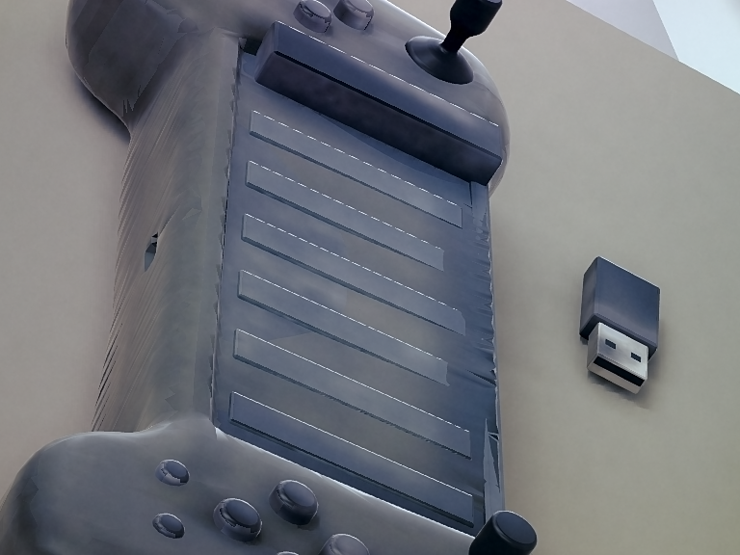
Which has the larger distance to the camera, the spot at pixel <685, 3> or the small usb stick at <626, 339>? spot at pixel <685, 3>
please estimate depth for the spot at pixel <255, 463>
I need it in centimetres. 46.8
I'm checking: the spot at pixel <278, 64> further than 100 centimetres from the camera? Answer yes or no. No
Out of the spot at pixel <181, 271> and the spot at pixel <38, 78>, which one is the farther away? spot at pixel <38, 78>
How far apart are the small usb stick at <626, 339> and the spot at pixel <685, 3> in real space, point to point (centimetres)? 96.6
